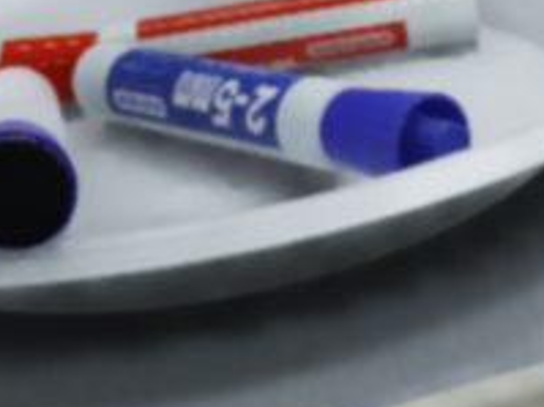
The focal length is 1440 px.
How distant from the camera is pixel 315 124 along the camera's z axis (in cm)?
26.7

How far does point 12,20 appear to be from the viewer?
0.386 meters

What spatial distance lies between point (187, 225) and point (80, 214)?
8.5 cm

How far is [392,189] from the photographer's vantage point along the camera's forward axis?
21.4 cm

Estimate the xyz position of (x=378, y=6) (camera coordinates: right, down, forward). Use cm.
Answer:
(2.5, -4.7, 34.3)

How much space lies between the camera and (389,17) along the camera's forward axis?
343mm

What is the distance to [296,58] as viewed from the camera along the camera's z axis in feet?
1.145

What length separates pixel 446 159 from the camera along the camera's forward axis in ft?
0.717

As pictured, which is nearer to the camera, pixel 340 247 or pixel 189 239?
pixel 189 239

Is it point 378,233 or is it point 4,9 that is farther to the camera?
point 4,9

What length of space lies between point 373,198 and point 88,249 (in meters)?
0.042

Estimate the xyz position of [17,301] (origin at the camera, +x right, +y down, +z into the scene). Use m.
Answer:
(-0.044, 0.017, 0.256)

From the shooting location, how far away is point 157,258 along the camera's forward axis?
21.1 centimetres

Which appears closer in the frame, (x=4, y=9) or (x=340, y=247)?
(x=340, y=247)

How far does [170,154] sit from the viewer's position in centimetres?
31.8

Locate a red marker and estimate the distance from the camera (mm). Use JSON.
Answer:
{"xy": [239, 25], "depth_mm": 346}

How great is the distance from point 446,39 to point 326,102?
0.089 m

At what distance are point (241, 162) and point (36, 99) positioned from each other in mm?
54
